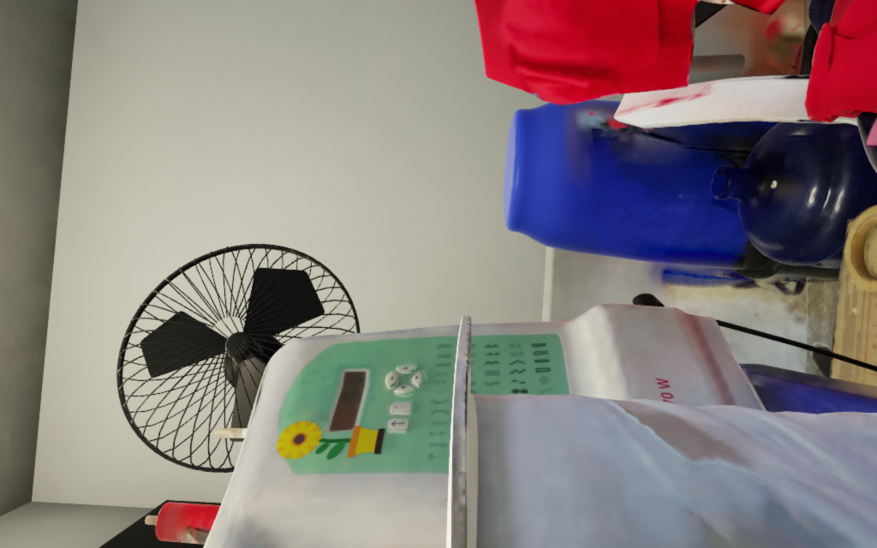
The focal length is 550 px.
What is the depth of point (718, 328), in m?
0.35
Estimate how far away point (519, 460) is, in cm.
9.5
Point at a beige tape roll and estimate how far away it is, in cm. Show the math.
Position in the image: (855, 237)
Edge pixels: (860, 213), (860, 288)
Size in the image = 288 - 213 = 75 px
Physical size ≈ 9.6 cm
Depth = focal length · physical size / size in the image = 550 · 9.6 / 75 = 70.4 cm
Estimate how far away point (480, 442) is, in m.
0.10
